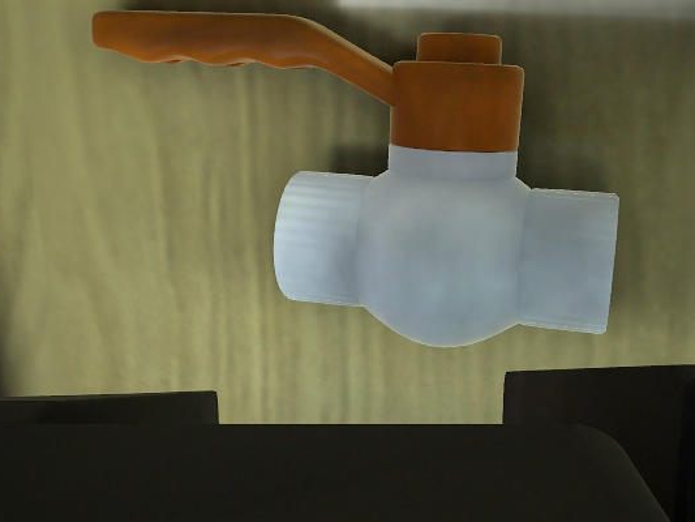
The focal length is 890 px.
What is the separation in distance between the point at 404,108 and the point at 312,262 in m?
0.04

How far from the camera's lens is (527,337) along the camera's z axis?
22.2 centimetres

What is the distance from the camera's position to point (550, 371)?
12.1 cm

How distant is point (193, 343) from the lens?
0.812 feet

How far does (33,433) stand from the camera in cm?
7.5

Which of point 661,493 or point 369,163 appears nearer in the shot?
point 661,493

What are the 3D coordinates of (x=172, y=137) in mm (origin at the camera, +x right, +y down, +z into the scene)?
(-44, -31, 224)

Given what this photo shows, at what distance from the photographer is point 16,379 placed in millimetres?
269

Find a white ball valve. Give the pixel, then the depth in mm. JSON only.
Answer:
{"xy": [428, 249], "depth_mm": 174}

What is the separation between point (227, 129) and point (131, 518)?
161mm

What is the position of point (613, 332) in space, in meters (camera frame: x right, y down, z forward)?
(0.065, 0.017, 0.215)

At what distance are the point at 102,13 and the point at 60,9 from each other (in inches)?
1.03

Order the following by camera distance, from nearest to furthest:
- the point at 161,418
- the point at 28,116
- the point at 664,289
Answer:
the point at 161,418, the point at 664,289, the point at 28,116

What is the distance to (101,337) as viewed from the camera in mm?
255

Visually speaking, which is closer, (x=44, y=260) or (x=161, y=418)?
(x=161, y=418)

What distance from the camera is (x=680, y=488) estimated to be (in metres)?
0.08

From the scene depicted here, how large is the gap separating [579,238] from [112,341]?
141 mm

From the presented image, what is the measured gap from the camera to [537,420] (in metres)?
0.13
